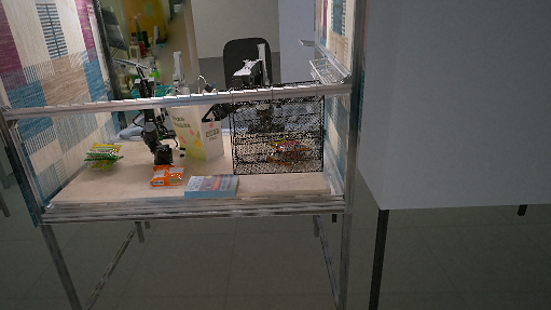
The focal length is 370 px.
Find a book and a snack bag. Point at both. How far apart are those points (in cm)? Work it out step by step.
Book: at (222, 180), depth: about 142.2 cm
Snack bag: at (170, 176), depth: about 150.6 cm
Offset in the image plane: about 21.8 cm
Depth offset = 150.6 - 142.2 = 8.4 cm
Distance = sqrt(offset in the image plane^2 + depth offset^2) = sqrt(21.8^2 + 8.4^2) = 23.4 cm
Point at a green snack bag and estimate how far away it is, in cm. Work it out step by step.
Position in the image: (105, 151)
Opposite edges: (90, 148), (118, 151)
Apparent size = sqrt((118 - 90)^2 + (151 - 148)^2) = 28 px
True size: about 12.4 cm
Distance = focal length * true size / apparent size = 370 * 12.4 / 28 = 163.9 cm
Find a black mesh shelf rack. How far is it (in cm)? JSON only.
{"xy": [307, 133], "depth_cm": 124.0}
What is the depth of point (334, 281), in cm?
179.7
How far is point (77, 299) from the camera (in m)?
1.68
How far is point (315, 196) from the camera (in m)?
1.38
